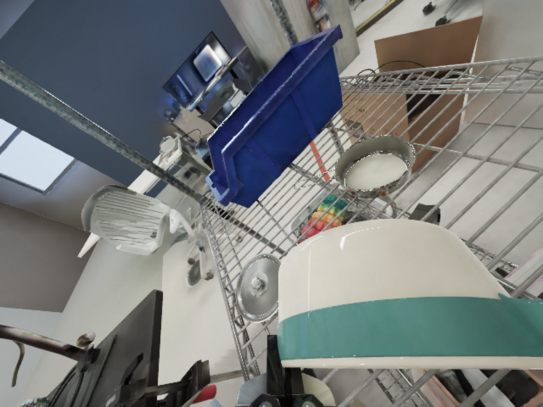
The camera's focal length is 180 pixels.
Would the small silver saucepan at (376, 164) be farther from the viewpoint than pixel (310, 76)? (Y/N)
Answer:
N.
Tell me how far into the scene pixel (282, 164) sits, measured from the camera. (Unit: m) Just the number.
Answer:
0.38
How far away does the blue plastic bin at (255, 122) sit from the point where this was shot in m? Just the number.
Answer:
0.29
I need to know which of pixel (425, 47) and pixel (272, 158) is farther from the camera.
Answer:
pixel (425, 47)
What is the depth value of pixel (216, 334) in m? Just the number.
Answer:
1.10
